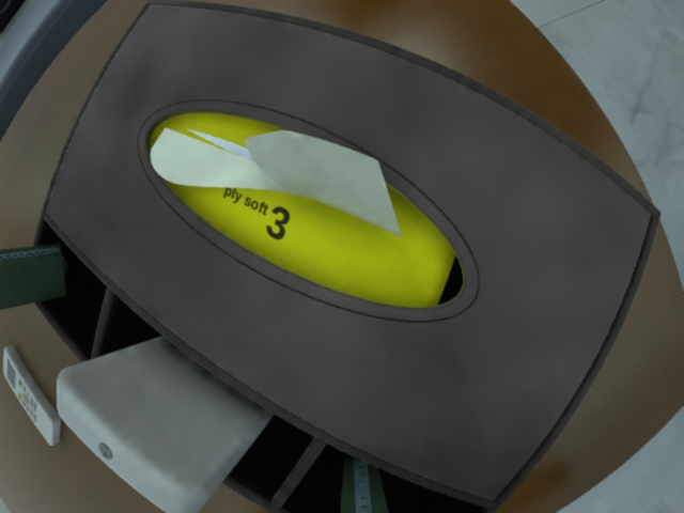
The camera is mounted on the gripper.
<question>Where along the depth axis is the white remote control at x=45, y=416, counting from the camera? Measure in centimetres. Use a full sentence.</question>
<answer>The white remote control at x=45, y=416 lies at roughly 21.8 cm from the camera.</answer>
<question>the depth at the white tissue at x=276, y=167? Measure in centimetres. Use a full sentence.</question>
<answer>The distance from the camera to the white tissue at x=276, y=167 is 4.9 cm.</answer>
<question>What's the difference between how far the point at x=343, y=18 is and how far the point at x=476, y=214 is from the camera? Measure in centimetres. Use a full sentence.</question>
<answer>The distance from the camera to the point at x=343, y=18 exceeds that to the point at x=476, y=214 by 10.4 cm.</answer>
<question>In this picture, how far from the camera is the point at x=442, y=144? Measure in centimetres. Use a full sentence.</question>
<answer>The point at x=442, y=144 lies at roughly 8.2 cm from the camera.</answer>
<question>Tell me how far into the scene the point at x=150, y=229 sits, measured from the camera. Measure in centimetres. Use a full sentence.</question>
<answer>The point at x=150, y=229 appears at a camera distance of 9.6 cm.</answer>
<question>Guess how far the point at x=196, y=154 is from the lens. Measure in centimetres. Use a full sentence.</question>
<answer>The distance from the camera to the point at x=196, y=154 comes out to 9.3 cm.</answer>
